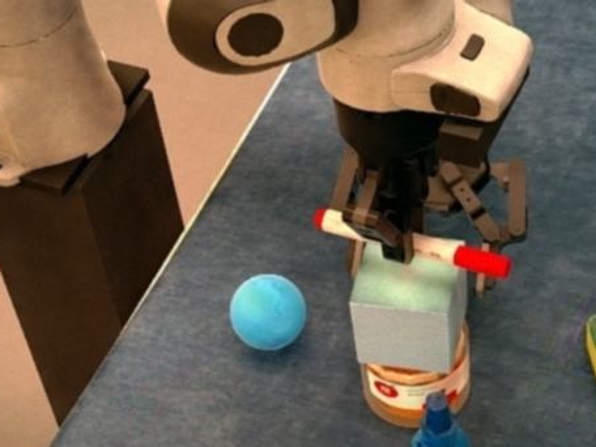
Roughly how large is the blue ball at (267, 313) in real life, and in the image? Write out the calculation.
Physical size ≈ 6.1 cm
Edges: (267, 274), (267, 349)
Size in the image = 349 - 274 = 75 px
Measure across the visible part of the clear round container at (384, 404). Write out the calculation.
Physical size ≈ 8.0 cm
Edges: (366, 398), (469, 384)
Size in the image = √((469 - 366)² + (398 - 384)²) = 104 px
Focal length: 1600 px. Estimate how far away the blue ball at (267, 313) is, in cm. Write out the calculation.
Depth = focal length × physical size / size in the image = 1600 × 6.1 / 75 = 130.1 cm
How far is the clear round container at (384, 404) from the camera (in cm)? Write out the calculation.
Depth = focal length × physical size / size in the image = 1600 × 8.0 / 104 = 123.1 cm
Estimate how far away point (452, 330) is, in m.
1.163
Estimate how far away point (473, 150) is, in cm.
97.2
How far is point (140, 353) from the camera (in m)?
1.326
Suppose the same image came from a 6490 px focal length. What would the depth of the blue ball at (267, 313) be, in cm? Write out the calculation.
Depth = focal length × physical size / size in the image = 6490 × 6.1 / 75 = 527.9 cm
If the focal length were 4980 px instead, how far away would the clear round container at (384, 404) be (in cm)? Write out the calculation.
Depth = focal length × physical size / size in the image = 4980 × 8.0 / 104 = 383.1 cm
